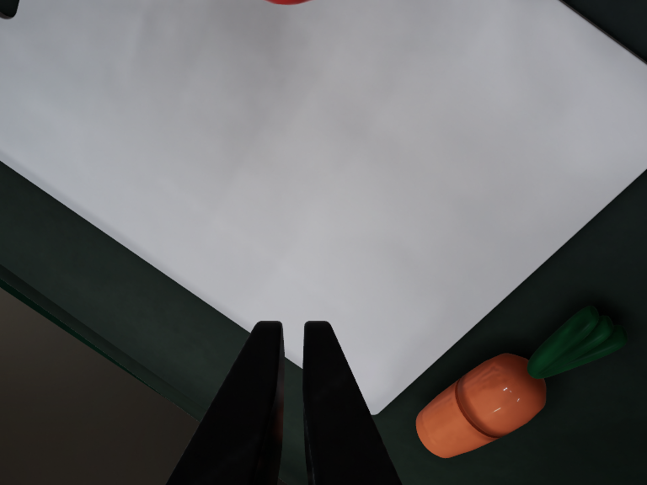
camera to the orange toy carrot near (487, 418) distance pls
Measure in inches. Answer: 14.8
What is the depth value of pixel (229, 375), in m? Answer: 0.093
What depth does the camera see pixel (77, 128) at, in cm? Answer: 40.3
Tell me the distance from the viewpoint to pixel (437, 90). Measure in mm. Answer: 319
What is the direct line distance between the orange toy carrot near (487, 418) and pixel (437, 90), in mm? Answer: 189
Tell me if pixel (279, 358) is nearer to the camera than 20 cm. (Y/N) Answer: Y
